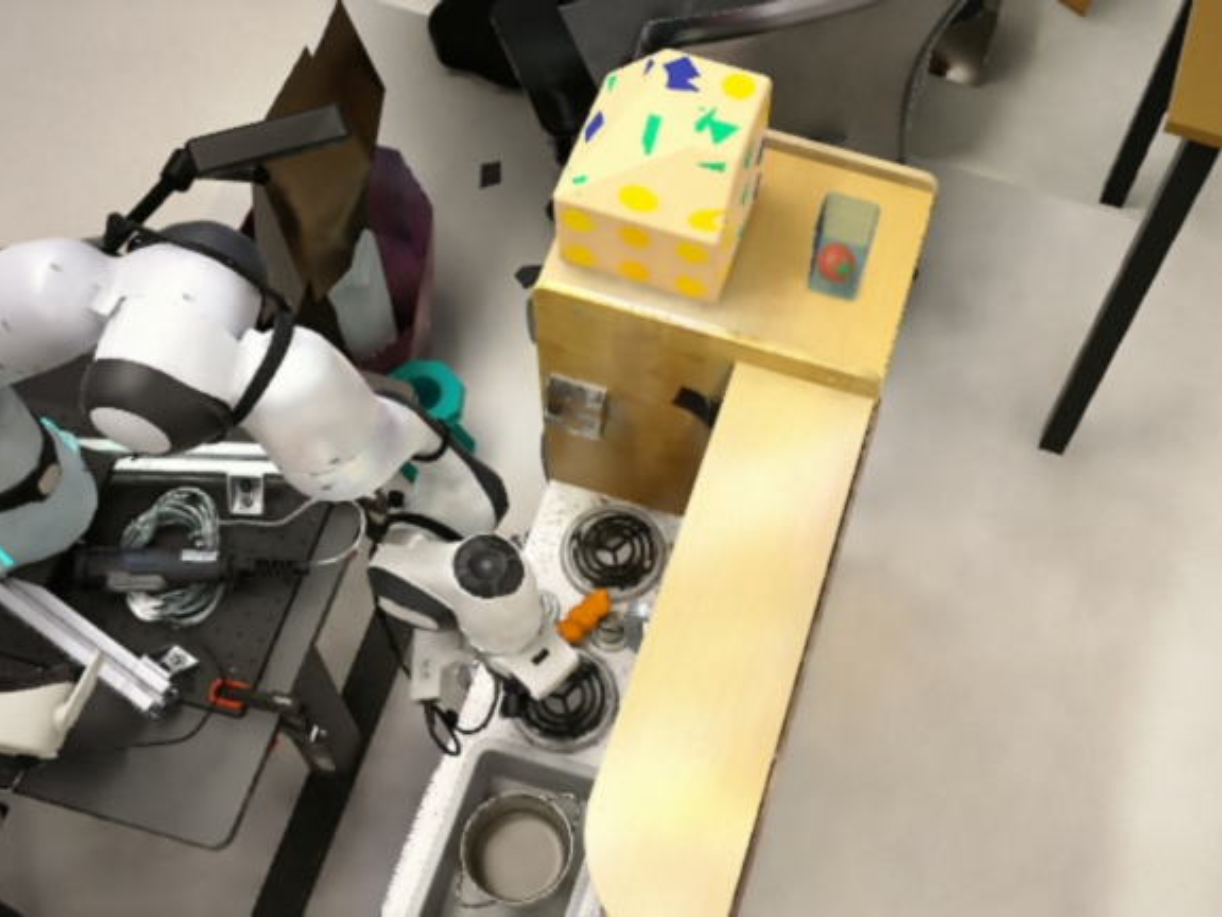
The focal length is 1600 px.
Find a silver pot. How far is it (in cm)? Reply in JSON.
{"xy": [529, 828], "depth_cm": 194.9}
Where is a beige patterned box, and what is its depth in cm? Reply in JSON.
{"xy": [688, 170], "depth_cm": 159.7}
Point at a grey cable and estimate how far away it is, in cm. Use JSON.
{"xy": [206, 533], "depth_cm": 183.6}
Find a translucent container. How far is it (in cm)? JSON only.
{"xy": [843, 234], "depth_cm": 172.1}
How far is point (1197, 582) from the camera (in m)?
2.734
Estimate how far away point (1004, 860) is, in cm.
248.7
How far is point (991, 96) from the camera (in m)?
3.189
